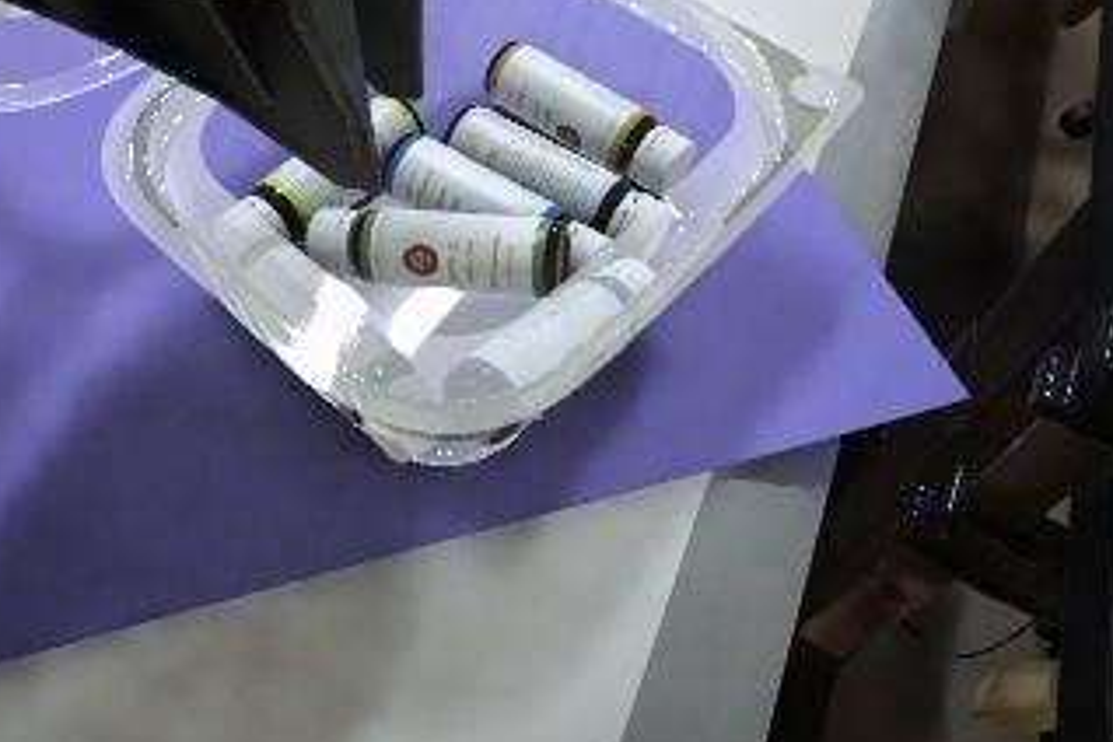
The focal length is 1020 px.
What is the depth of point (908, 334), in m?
0.326
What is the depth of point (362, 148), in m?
0.247
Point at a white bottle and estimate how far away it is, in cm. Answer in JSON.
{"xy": [607, 141], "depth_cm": 34.9}
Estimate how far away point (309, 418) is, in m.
0.298
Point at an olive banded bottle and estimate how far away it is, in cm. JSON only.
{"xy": [498, 264], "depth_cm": 29.4}
